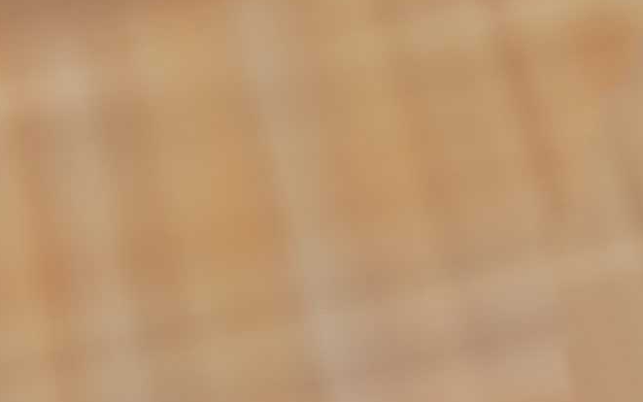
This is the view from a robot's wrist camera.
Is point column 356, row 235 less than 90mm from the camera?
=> Nope
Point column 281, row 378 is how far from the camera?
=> Roughly 177mm
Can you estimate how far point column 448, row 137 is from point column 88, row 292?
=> Roughly 56mm
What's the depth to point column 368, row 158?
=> Roughly 189mm
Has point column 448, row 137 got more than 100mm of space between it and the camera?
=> Yep
